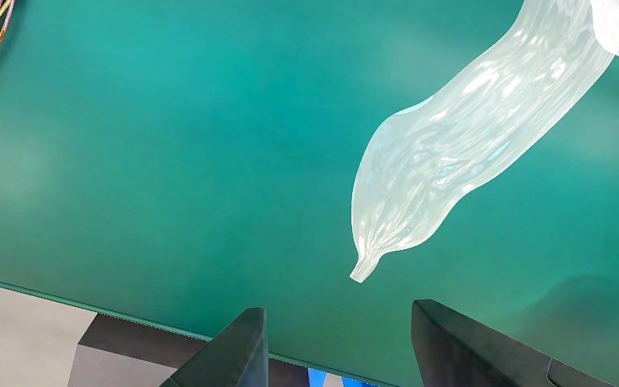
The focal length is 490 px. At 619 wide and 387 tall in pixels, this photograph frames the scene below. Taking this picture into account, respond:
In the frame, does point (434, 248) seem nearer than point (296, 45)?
No

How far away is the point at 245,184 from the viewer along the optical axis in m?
0.251

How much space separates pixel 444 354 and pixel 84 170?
0.689ft

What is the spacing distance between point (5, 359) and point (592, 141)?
4.099 feet

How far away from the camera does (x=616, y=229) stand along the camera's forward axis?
0.272 m

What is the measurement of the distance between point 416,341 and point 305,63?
16.3 centimetres

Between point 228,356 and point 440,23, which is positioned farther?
point 440,23

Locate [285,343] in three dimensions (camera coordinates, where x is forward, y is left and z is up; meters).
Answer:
(0.278, 0.014, -0.086)

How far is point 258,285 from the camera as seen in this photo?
267 millimetres

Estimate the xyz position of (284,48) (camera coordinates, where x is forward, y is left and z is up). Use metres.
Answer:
(0.234, 0.012, 0.068)

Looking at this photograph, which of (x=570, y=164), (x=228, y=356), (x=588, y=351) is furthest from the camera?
(x=588, y=351)

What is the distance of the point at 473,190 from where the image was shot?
260 millimetres

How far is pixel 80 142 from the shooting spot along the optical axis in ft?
0.784

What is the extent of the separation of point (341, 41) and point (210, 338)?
6.83 inches

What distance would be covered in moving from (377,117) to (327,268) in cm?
8.4

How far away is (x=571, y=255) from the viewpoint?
27.5 centimetres

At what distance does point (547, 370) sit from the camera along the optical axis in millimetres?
71

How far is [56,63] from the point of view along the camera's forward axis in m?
0.228

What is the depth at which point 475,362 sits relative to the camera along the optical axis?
0.251 ft

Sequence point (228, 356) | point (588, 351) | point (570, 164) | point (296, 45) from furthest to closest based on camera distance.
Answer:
1. point (588, 351)
2. point (570, 164)
3. point (296, 45)
4. point (228, 356)

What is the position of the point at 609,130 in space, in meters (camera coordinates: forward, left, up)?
(0.256, -0.153, 0.032)

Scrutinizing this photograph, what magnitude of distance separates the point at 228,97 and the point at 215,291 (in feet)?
0.342
